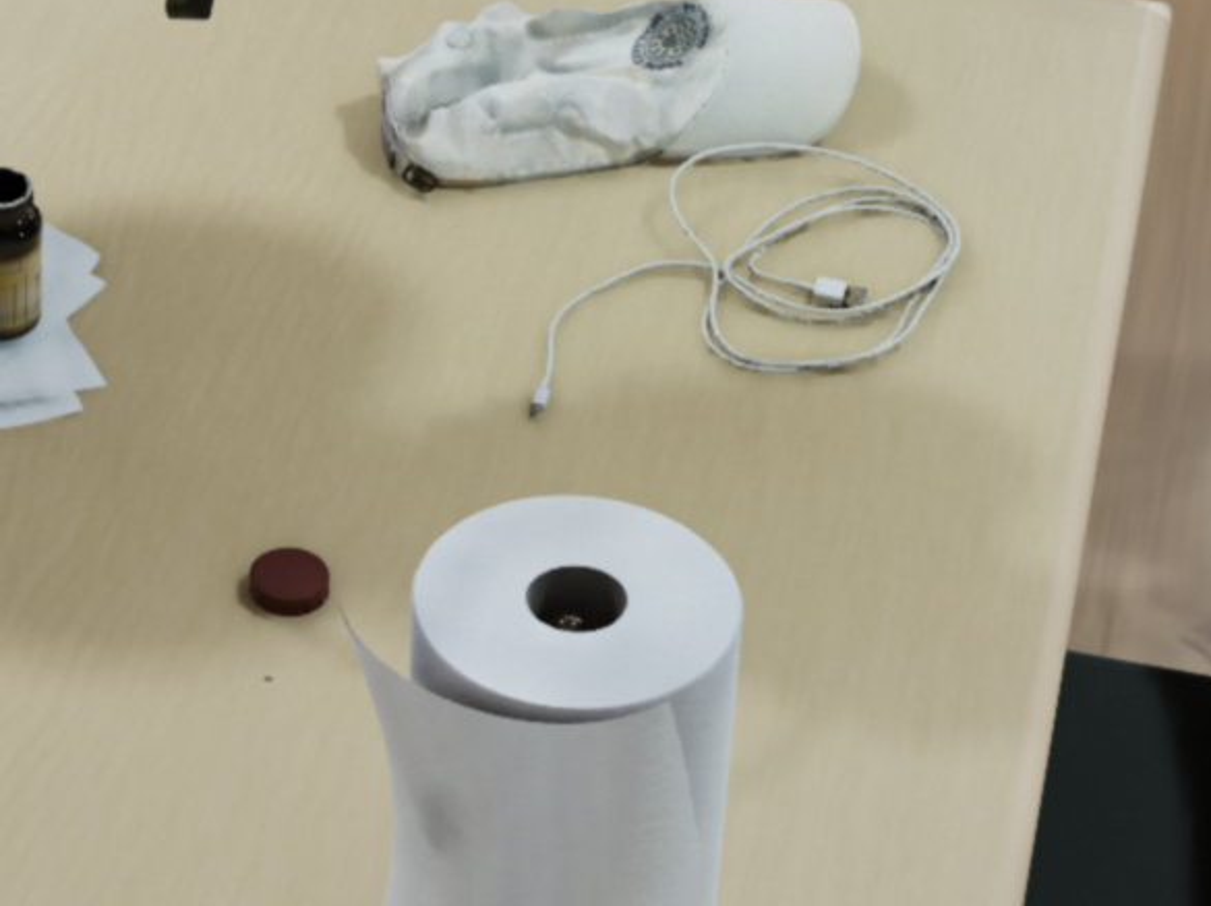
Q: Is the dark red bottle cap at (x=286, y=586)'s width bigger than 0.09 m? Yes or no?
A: no
